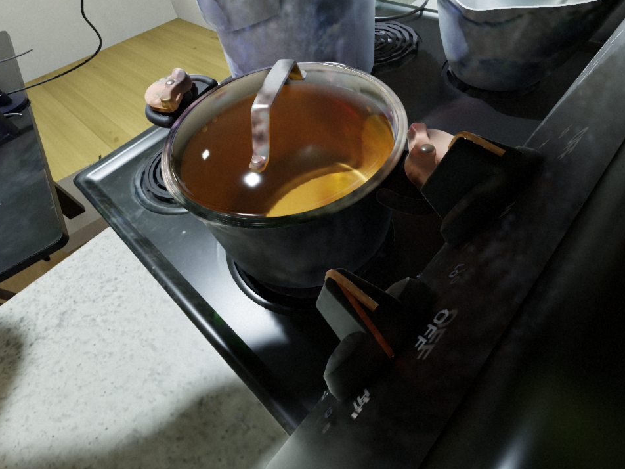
If you measured straight from the surface at [282, 268] to the surface at [306, 16] with a ruler, what would you get? Use a full sentence. -> Going straight from the surface at [282, 268] to the surface at [306, 16] covers 32.4 cm.
The surface at [96, 429] closer than 20 cm to the lens? Yes or no? -> no
Give me the range from the camera to the surface at [282, 268]. Use a full sentence. -> In this image, the depth of the surface at [282, 268] is roughly 29.6 cm.
Between the surface at [254, 6] and the surface at [389, 267], how far is it? Use a full sentence. -> Measured point to point, the surface at [389, 267] and the surface at [254, 6] are 35.6 cm apart.
What's the as-the-crow-flies distance from the surface at [448, 296] to the surface at [577, 151]? Use a full sentence. -> The Euclidean distance from the surface at [448, 296] to the surface at [577, 151] measures 5.5 cm.
Give me the depth of the surface at [254, 6]. Use a full sentence. -> In camera coordinates, the surface at [254, 6] has a depth of 38.3 cm.
Which has more distance from the camera: the surface at [577, 151] or the surface at [306, 16]? Use a full sentence. -> Comparing the surface at [577, 151] and the surface at [306, 16], the more distant object is the surface at [306, 16].
